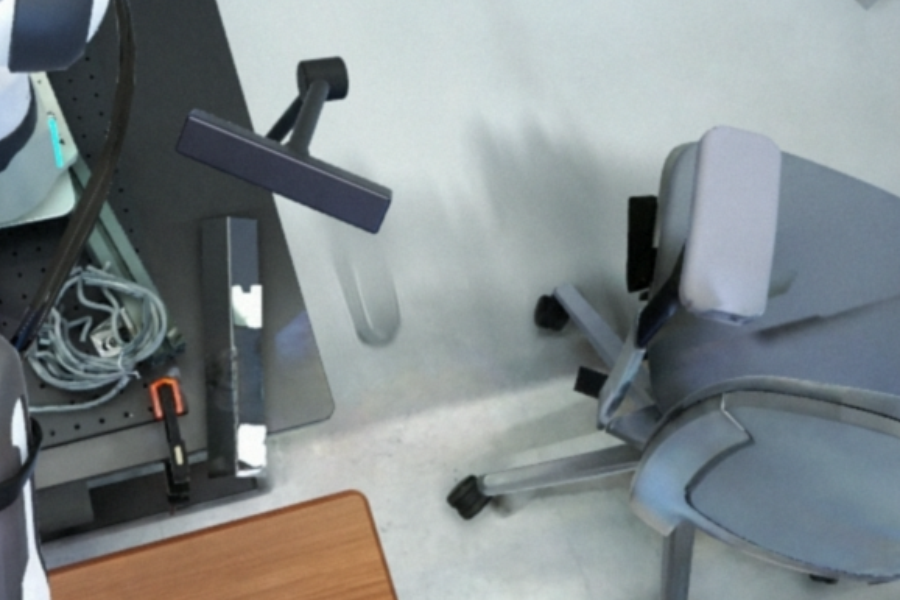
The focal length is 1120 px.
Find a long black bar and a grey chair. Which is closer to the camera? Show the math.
Long black bar: at (239, 430), depth ≈ 116.7 cm
Grey chair: at (788, 349), depth ≈ 151.5 cm
Comparison: 116.7 < 151.5
Closer to the camera: long black bar
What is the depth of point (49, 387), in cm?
115.8
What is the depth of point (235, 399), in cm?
117.9
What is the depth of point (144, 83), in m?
1.340
